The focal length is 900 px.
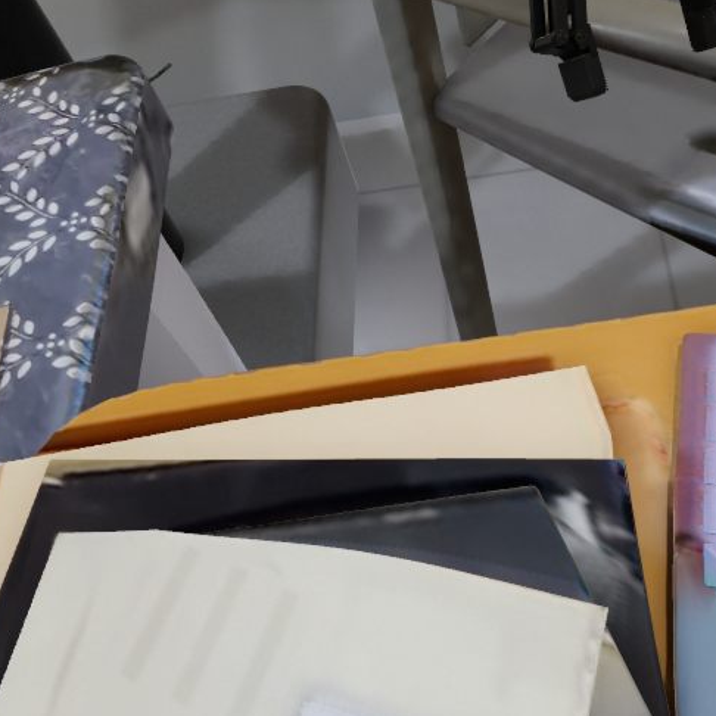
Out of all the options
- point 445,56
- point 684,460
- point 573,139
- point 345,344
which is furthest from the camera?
point 445,56

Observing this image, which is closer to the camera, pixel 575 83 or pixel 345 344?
pixel 575 83

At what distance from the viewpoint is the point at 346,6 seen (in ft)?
5.644

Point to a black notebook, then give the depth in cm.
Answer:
[494, 542], 24.6 cm

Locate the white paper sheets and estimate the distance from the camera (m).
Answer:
[500, 663], 0.227 m

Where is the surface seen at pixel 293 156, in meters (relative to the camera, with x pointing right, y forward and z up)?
(-0.084, 1.176, 0.264)

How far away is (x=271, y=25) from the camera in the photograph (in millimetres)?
1743

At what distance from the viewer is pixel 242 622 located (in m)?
0.253

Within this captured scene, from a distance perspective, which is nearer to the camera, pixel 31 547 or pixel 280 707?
pixel 280 707

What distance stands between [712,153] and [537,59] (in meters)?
0.194

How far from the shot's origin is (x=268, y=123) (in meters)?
1.222

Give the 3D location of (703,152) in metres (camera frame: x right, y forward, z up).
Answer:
(0.281, 0.730, 0.167)

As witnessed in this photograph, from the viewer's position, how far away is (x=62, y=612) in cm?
26.9

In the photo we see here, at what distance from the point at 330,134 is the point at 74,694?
1046 mm

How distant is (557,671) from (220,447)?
0.500ft

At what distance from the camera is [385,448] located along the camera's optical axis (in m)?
0.313

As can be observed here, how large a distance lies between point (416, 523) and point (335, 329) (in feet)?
2.902

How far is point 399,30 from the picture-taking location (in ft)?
2.499

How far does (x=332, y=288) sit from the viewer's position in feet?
3.746
